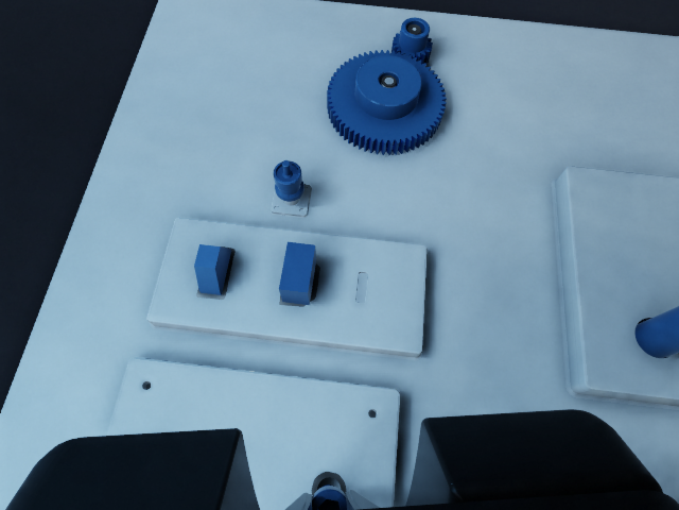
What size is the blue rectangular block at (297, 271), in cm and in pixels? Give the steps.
Actual size ≈ 2.5 cm
Edges: (293, 302), (302, 243)
Apparent size = √((302 − 293)² + (302 − 243)²) = 60 px
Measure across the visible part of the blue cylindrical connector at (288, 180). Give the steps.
Actual size ≈ 1.2 cm
Edges: (274, 182), (302, 179)
Apparent size = √((302 − 274)² + (182 − 179)²) = 28 px
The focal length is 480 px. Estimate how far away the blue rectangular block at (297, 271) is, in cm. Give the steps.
Distance = focal length × actual size / apparent size = 480 × 2.5 / 60 = 20.0 cm
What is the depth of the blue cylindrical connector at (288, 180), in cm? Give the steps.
Distance = focal length × actual size / apparent size = 480 × 1.2 / 28 = 20.6 cm
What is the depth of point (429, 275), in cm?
22.0
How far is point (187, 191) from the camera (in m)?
0.235
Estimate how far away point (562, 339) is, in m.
0.209
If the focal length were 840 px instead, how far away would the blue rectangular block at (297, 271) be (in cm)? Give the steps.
Distance = focal length × actual size / apparent size = 840 × 2.5 / 60 = 35.0 cm
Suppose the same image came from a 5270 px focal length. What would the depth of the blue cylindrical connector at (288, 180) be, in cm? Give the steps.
Distance = focal length × actual size / apparent size = 5270 × 1.2 / 28 = 225.9 cm
